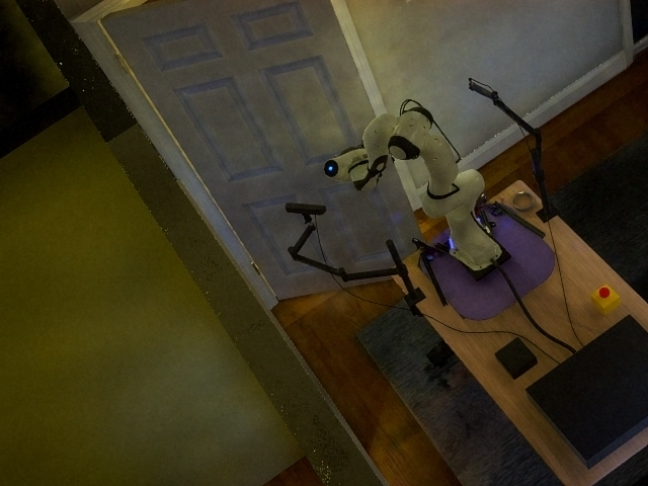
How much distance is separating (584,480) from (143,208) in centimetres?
179.3

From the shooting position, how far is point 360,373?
5179 millimetres

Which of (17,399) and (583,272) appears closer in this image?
(17,399)

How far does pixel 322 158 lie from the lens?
460.6cm

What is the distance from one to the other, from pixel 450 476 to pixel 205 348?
134.4cm

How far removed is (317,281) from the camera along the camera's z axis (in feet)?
17.712

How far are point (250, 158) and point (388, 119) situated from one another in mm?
786

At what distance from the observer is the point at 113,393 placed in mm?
4022

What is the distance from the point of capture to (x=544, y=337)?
416.6 cm

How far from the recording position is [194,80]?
13.699ft

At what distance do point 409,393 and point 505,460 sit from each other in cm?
55.6

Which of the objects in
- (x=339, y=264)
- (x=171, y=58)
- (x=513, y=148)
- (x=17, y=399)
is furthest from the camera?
(x=513, y=148)

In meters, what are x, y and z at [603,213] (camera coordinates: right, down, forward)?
(1.346, -0.144, 5.260)

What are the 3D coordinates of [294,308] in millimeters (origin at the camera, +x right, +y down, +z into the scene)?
(-150, 328, 5488)

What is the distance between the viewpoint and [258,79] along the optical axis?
418.2cm

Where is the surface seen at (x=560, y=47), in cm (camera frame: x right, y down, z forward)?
(115.2, -95.5, 533.2)

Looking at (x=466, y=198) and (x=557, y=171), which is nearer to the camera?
(x=466, y=198)

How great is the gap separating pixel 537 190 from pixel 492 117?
0.425 m

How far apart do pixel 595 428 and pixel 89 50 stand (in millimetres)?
2250

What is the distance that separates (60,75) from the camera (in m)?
4.306

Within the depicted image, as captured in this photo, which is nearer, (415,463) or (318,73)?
(318,73)

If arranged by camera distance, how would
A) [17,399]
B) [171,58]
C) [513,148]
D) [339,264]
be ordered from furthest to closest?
[513,148] → [339,264] → [171,58] → [17,399]

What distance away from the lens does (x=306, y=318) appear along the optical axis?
543.5 cm
